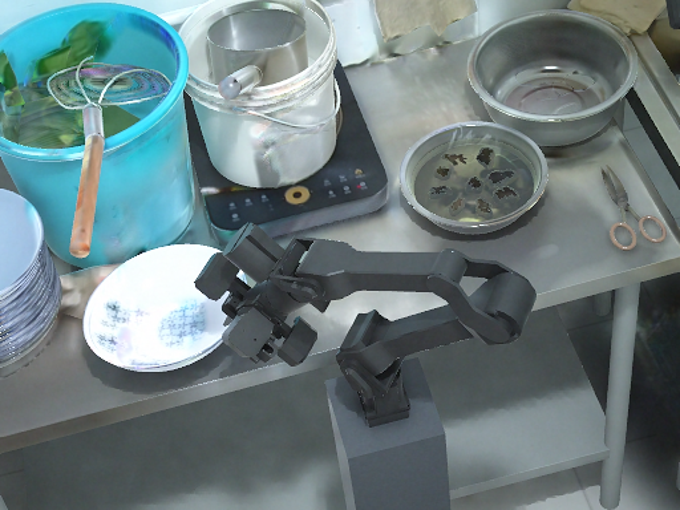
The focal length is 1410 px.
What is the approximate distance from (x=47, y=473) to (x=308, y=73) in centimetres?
100.5

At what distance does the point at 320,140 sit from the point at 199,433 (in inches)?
28.61

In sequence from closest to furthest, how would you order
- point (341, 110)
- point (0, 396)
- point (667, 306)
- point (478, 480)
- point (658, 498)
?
point (0, 396), point (341, 110), point (478, 480), point (658, 498), point (667, 306)

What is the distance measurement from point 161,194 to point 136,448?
0.71 m

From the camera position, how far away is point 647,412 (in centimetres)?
284.0

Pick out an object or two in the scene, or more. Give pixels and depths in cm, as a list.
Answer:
- wire mesh strainer (94, 142): 192.4 cm
- large steel bowl (543, 55): 241.4 cm
- steel pot (274, 39): 226.3 cm
- scissors (615, 191): 221.3 cm

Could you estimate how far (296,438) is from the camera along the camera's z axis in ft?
8.64

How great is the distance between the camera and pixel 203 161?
7.517ft

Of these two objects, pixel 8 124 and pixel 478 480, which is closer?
pixel 8 124

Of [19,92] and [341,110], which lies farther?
[341,110]

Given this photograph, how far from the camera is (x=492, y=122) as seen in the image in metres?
2.26

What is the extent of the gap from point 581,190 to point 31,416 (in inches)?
35.98

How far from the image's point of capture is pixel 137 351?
6.725 ft

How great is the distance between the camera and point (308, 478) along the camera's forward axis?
2.57 m

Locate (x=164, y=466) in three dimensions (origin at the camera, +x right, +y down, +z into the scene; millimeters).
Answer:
(-327, 394, 2620)

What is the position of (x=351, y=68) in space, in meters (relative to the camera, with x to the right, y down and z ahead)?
(0.020, -0.329, 2.481)

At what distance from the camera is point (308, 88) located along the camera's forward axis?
2108mm

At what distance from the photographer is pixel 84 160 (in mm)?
1897
